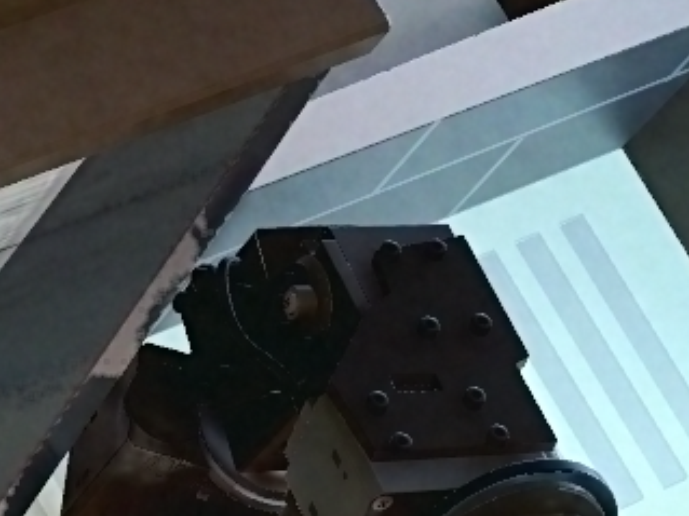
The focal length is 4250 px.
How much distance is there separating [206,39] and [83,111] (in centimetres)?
3.3

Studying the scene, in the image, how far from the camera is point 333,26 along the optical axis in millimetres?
814

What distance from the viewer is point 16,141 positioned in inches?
30.35

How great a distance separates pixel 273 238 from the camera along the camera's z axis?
3.186 feet

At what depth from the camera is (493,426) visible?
0.894 meters

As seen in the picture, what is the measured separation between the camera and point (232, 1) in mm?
806

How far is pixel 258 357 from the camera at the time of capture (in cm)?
94.4

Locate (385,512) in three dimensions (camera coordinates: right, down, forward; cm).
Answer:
(0.9, 5.3, 88.2)

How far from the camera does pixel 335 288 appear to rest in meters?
0.926

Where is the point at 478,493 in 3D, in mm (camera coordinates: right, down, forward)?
(28, 49, 879)

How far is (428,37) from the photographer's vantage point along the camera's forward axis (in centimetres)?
201.3

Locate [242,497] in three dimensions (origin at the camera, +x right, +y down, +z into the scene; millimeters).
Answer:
(-24, 56, 985)

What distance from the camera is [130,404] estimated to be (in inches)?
38.69
